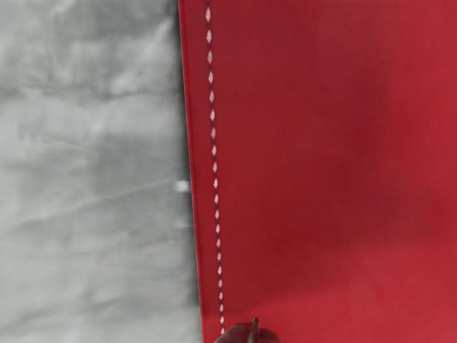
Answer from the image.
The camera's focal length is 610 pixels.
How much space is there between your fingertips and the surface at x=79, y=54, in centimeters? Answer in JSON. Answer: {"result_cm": 4.7}
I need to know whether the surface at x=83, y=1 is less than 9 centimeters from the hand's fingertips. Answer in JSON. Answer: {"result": true}
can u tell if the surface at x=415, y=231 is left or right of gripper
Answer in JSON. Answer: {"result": "right"}
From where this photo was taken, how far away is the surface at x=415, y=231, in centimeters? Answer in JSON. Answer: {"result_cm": 12.3}
